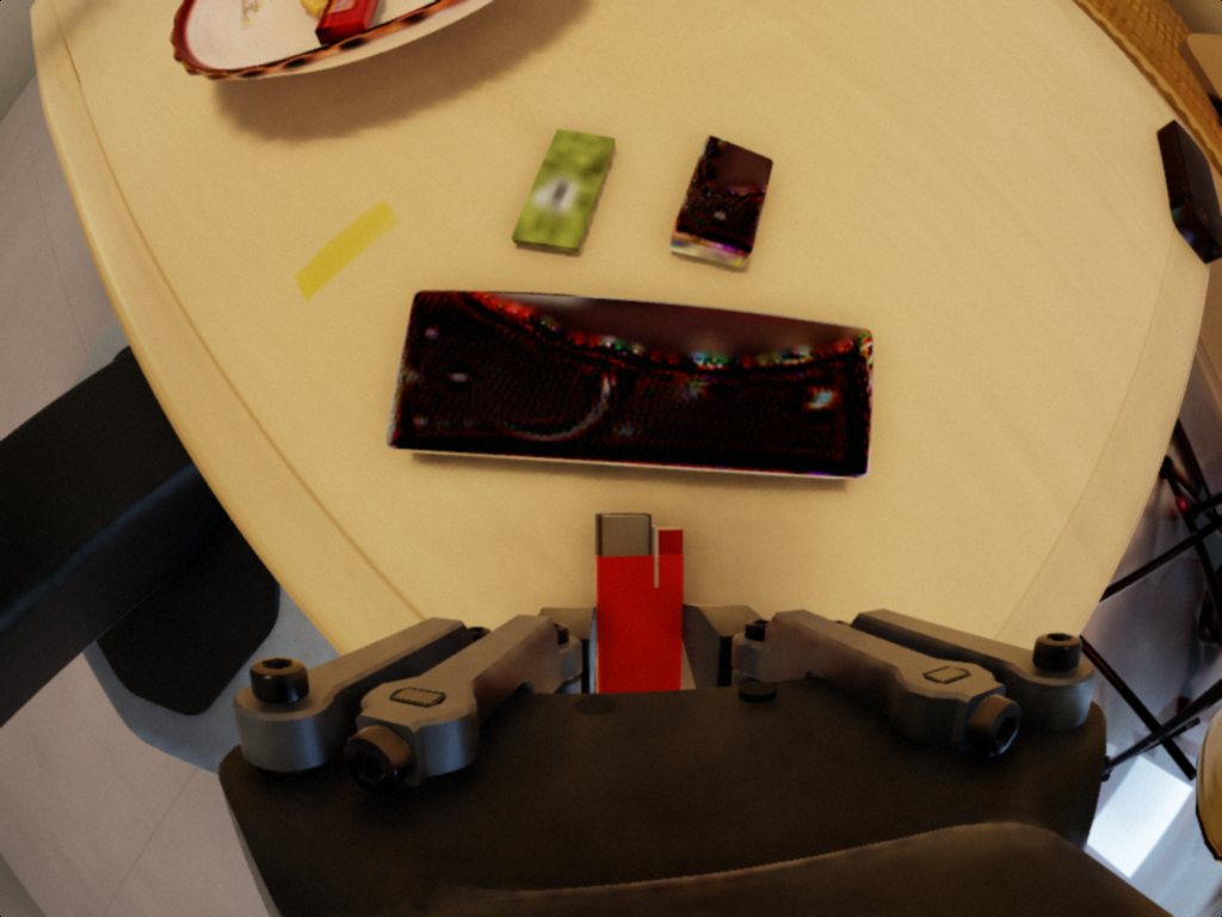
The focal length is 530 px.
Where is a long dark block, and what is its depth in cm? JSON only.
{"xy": [493, 377], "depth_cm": 15.4}
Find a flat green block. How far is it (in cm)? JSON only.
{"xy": [580, 153], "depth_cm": 17.4}
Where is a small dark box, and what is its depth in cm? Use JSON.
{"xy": [730, 185], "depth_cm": 16.5}
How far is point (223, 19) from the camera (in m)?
0.16
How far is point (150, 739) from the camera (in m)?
0.32
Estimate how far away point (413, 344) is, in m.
0.15
